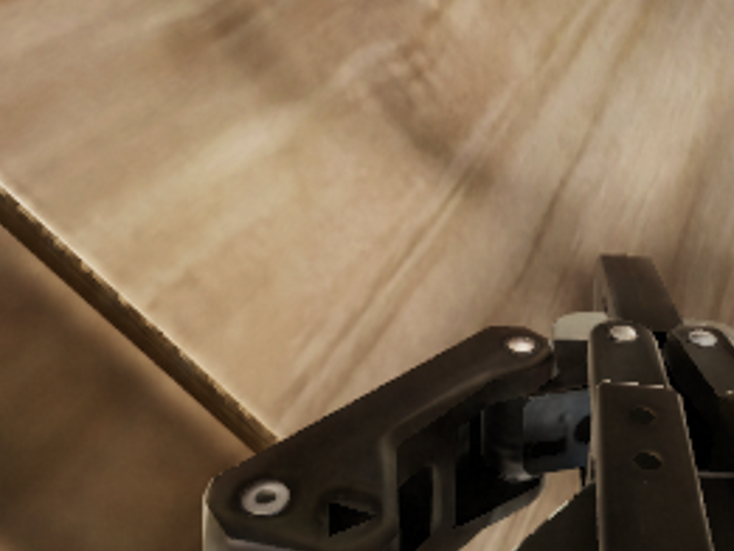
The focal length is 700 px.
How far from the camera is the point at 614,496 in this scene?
79 millimetres

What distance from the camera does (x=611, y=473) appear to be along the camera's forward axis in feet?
0.269

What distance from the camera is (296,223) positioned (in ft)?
0.464

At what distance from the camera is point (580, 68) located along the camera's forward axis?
0.619 ft

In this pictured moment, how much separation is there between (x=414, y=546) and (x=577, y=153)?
0.114 metres

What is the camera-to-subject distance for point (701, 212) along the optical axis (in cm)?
19.9

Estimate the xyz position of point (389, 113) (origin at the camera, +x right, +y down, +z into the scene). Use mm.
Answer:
(7, -38, 156)

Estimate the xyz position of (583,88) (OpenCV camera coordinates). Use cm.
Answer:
(6.4, -5.4, 18.7)

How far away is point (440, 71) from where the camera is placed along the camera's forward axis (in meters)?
0.165

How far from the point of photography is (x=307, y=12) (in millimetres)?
152

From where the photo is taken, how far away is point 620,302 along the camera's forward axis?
0.444ft

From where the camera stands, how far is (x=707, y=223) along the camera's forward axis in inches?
7.82

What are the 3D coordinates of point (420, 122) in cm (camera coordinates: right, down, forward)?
(1.4, -3.7, 16.0)
